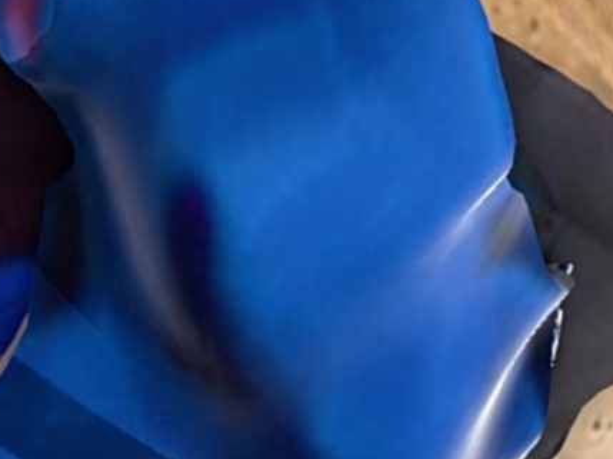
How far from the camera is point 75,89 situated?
6.7cm

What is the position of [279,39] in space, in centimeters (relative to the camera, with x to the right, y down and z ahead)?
(-0.2, -1.5, 5.1)

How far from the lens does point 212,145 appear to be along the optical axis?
54mm

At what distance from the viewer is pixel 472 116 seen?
0.053m

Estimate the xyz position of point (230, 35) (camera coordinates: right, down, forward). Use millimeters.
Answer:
(-6, -16, 52)

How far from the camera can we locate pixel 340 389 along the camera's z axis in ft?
0.221

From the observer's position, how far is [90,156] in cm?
7.4

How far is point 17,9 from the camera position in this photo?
0.060m

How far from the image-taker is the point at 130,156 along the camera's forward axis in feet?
0.200

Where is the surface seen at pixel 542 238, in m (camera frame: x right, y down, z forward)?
(0.038, 0.002, 0.101)

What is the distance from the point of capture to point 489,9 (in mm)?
129

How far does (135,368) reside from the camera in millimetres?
71
